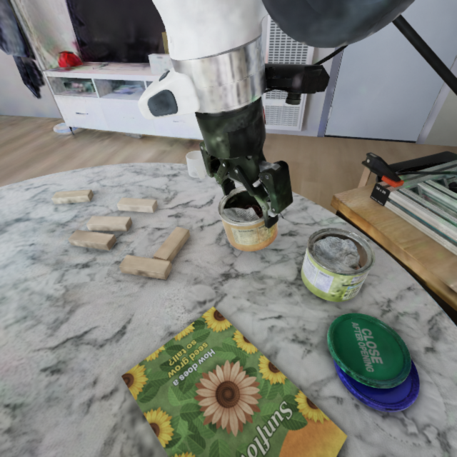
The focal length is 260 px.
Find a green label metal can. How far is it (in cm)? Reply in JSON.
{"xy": [327, 275], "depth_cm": 32.7}
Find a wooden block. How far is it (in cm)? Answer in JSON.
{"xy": [128, 267], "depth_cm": 39.3}
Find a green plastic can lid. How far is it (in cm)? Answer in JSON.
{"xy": [352, 346], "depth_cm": 29.9}
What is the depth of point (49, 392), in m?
0.283
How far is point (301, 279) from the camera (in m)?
0.386
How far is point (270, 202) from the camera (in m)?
0.307
